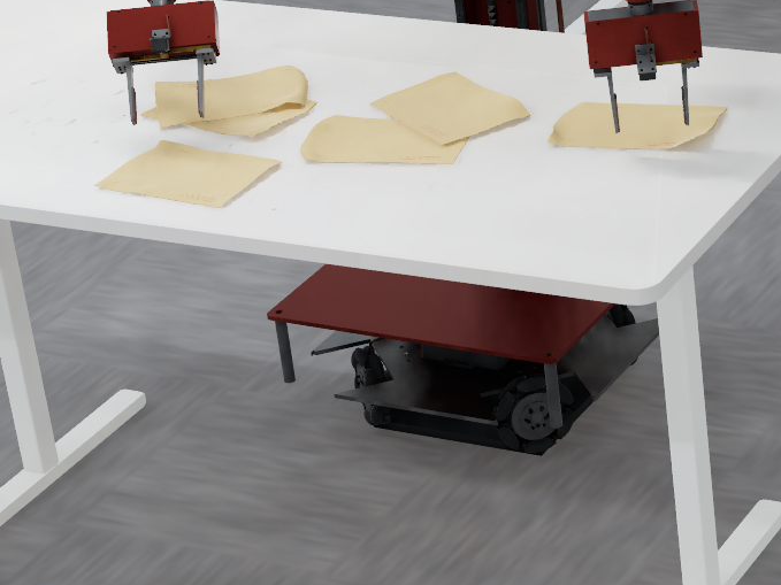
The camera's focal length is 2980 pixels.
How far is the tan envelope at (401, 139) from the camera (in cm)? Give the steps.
Actual size ≈ 24.7 cm
Endpoints: (306, 138), (466, 140)
Apparent size = √((466 - 306)² + (140 - 138)²) = 160 px
Distance from the camera = focal length · actual size / apparent size = 2980 · 24.7 / 160 = 460.0 cm
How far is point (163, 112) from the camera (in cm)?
464.3
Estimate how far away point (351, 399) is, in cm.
513.5
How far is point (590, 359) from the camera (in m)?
5.175
